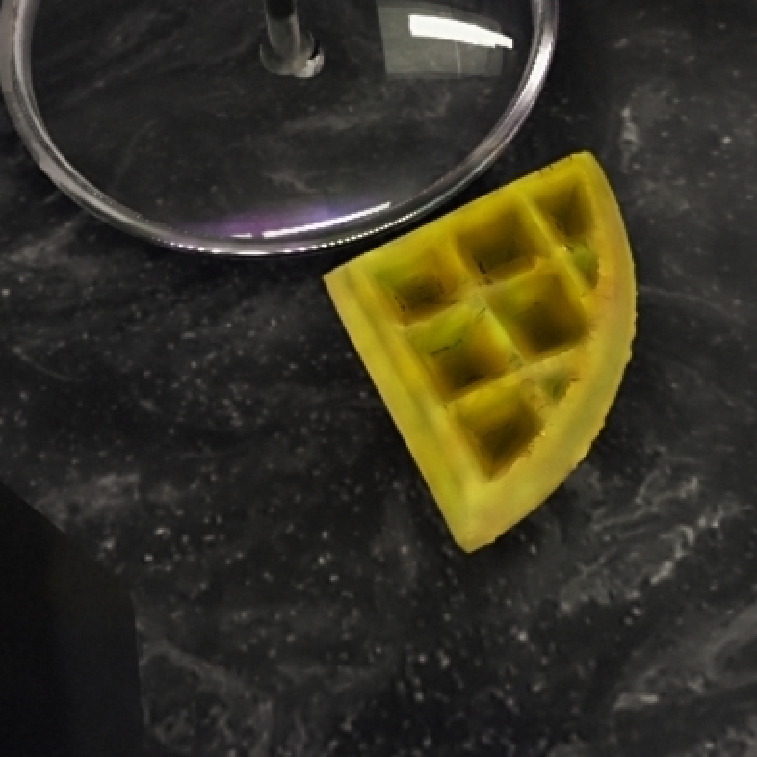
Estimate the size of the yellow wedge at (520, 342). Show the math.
Actual size ≈ 7.1 cm
Endpoints: (454, 210), (579, 461)
Size in pixels = √((579 - 454)² + (461 - 210)²) = 280 px
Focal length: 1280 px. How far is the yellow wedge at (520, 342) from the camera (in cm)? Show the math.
Depth = focal length · actual size / size in pixels = 1280 · 7.1 / 280 = 32.5 cm
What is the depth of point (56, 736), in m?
0.07
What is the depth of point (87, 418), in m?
0.34
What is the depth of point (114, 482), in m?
0.34
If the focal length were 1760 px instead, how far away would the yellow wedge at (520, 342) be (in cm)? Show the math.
Depth = focal length · actual size / size in pixels = 1760 · 7.1 / 280 = 44.6 cm
